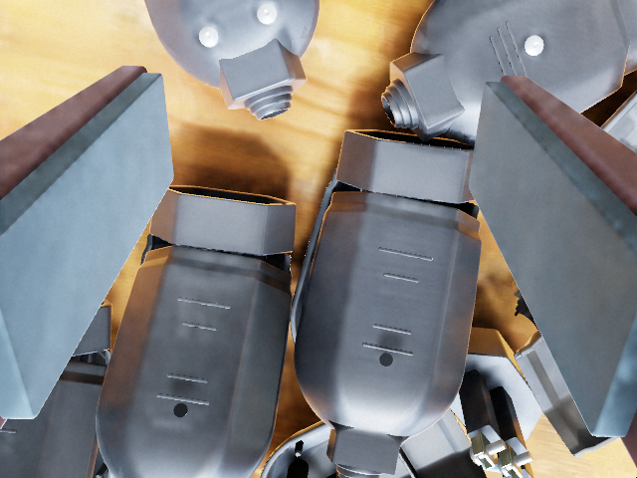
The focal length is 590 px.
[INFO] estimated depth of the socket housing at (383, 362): 14.4 cm
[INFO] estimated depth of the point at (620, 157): 6.6 cm
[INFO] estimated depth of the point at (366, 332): 14.5 cm
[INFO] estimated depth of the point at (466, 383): 16.4 cm
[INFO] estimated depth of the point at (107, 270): 7.6 cm
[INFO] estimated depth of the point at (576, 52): 14.3 cm
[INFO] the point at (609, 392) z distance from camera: 5.4 cm
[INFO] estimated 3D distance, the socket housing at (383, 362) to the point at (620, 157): 9.0 cm
